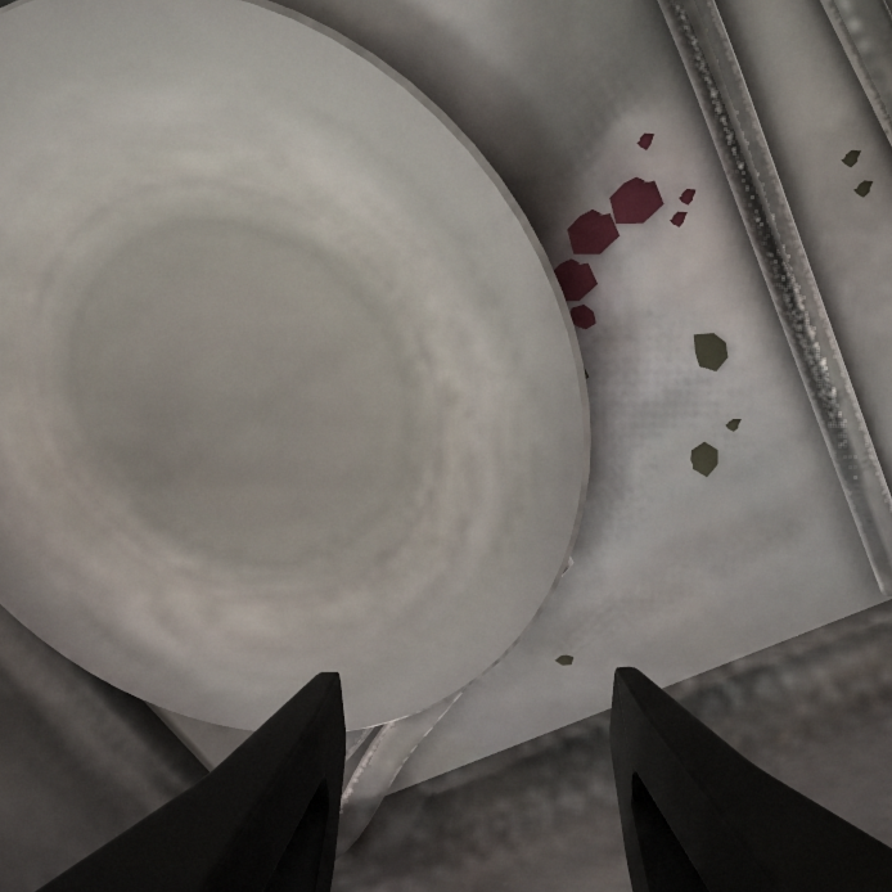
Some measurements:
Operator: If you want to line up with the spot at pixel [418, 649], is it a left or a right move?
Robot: Left.
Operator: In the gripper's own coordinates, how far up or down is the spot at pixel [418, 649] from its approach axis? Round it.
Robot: Down by 8 centimeters.
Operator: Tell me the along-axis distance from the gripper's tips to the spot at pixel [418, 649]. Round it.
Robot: 11 centimeters.
